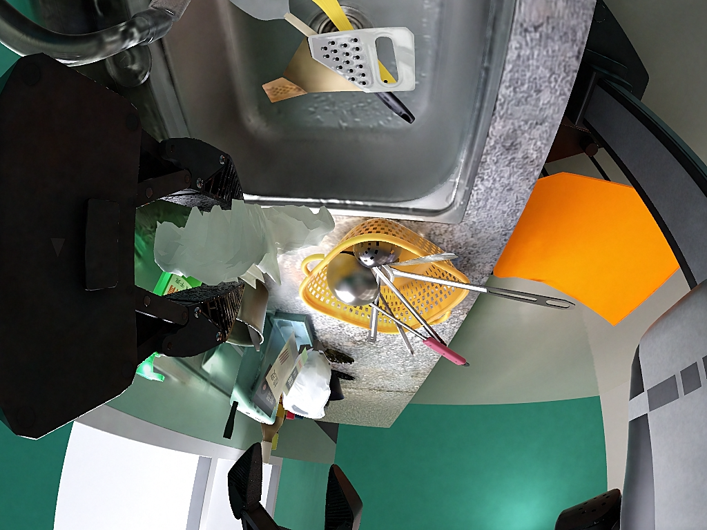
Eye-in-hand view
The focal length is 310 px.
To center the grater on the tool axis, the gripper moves 3 cm to the right and 28 cm up.
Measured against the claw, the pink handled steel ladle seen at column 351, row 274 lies right.
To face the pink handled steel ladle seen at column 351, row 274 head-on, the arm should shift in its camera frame down.
